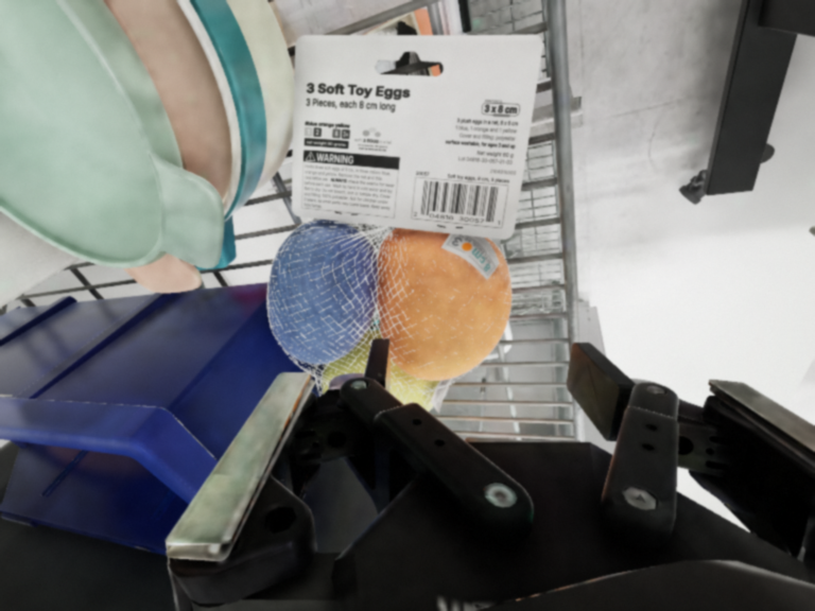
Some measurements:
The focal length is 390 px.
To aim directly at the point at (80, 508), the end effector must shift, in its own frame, down.
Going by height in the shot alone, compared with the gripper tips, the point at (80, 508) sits lower.
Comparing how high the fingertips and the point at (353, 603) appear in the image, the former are higher.
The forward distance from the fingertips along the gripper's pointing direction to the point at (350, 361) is 47 mm.
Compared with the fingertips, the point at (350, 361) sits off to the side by 64 mm left.
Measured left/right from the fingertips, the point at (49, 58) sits 166 mm left.
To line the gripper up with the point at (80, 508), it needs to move 267 mm left.
